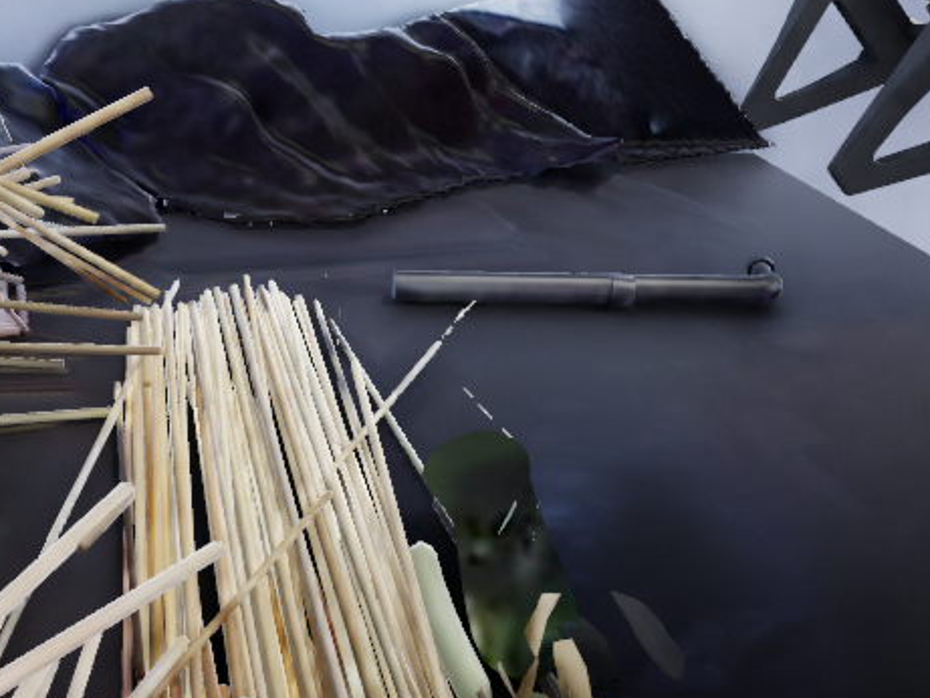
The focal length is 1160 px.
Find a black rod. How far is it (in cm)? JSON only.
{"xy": [682, 289], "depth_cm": 48.5}
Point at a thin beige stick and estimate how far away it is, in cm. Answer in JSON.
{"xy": [329, 555], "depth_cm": 30.1}
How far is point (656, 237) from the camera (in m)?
0.571
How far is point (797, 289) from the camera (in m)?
0.518
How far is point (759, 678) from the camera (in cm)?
28.3
